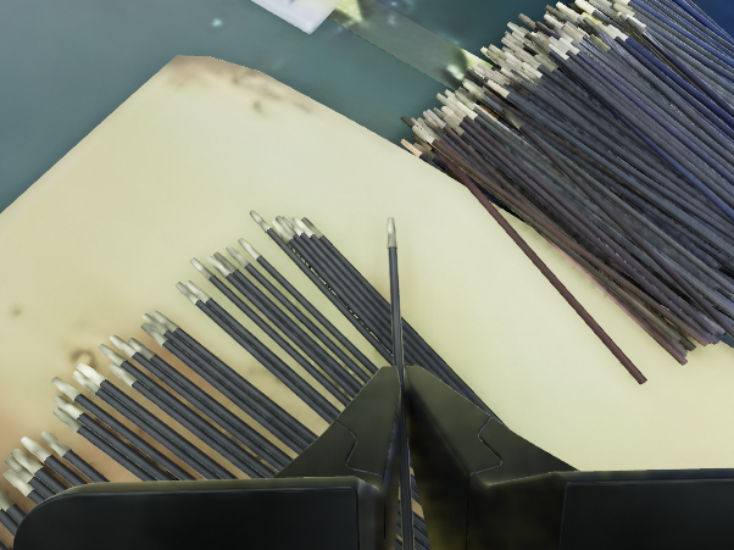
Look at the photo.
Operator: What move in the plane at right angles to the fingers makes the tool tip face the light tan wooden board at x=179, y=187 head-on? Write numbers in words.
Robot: Left: eighty-two millimetres; up: forty-eight millimetres
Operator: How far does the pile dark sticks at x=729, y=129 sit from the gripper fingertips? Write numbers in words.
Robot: One hundred eighty-three millimetres
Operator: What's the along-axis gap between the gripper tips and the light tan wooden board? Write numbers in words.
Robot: Sixty-six millimetres
